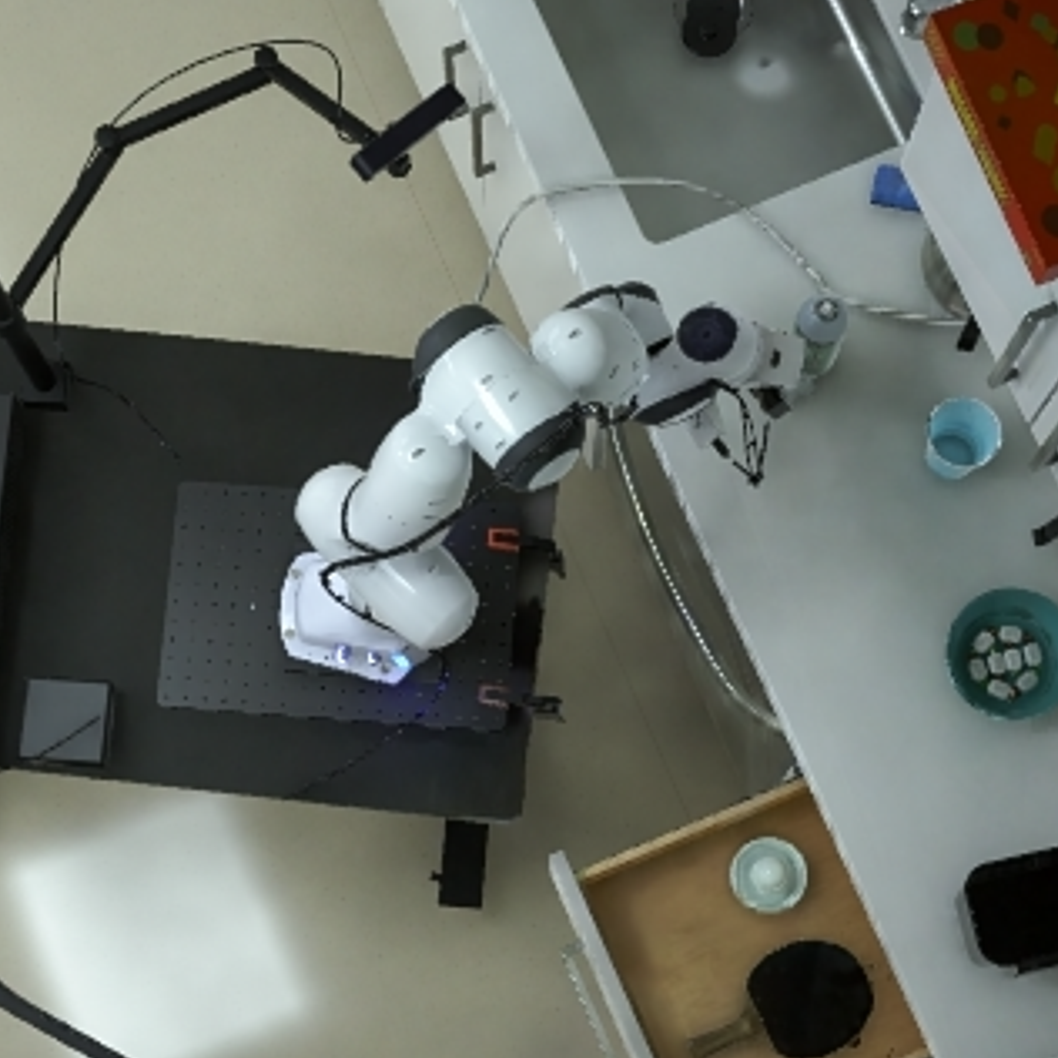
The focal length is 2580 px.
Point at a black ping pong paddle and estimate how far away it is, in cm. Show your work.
Pixel: (795, 979)
Endpoints: (778, 947), (781, 1057)
Size in pixels = sqrt((781 - 778)^2 + (1057 - 947)^2) = 110 px
Real size ≈ 14.3 cm
Distance = focal length * real size / size in pixels = 2580 * 14.3 / 110 = 335.4 cm
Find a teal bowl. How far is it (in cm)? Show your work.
Pixel: (972, 617)
Endpoints: (1014, 585), (1014, 719)
Size in pixels = 719 - 585 = 134 px
Real size ≈ 17.0 cm
Distance = focal length * real size / size in pixels = 2580 * 17.0 / 134 = 327.3 cm
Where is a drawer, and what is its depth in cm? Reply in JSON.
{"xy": [667, 965], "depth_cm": 342.5}
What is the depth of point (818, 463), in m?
3.39
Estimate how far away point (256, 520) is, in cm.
341.2
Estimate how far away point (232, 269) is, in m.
4.40
